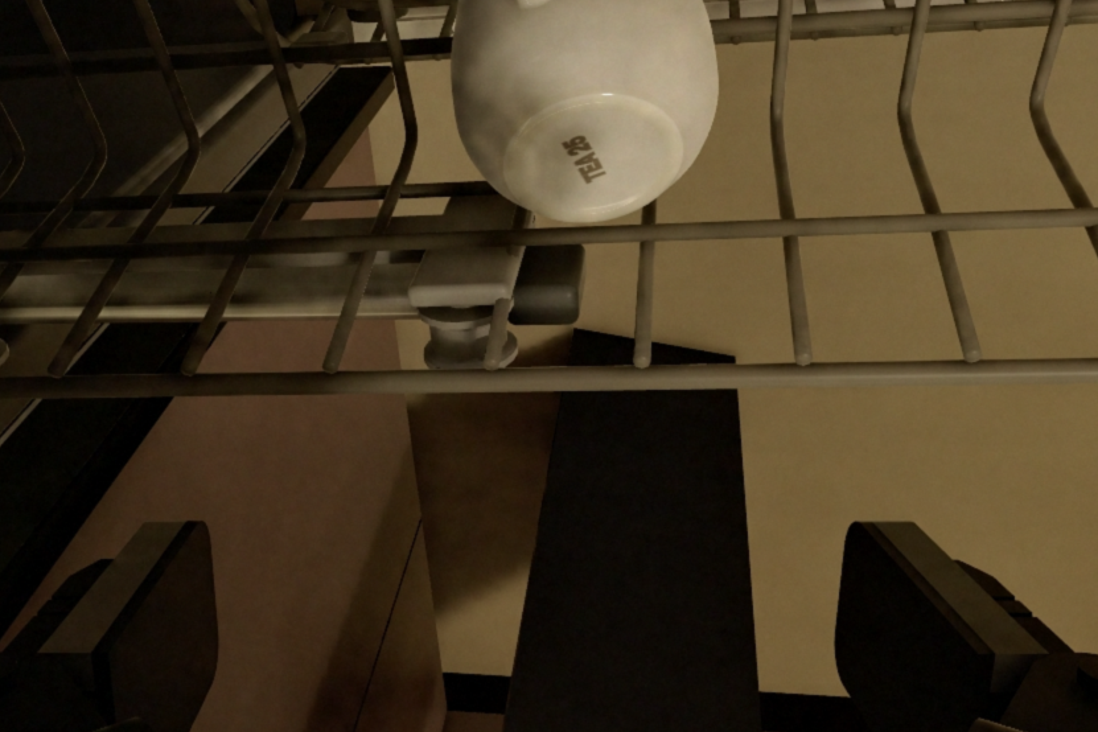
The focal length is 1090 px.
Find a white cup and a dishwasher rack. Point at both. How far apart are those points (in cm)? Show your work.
White cup: at (551, 24), depth ~ 24.3 cm
Dishwasher rack: at (473, 349), depth ~ 27.6 cm
Difference across the image ~ 7.2 cm
Depth difference = 27.6 - 24.3 = 3.3 cm
Distance = sqrt(difference across the image**2 + depth difference**2) = sqrt(7.2**2 + 3.3**2) = 7.9 cm
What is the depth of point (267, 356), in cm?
60.0
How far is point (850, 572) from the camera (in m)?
0.135
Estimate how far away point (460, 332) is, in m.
0.274
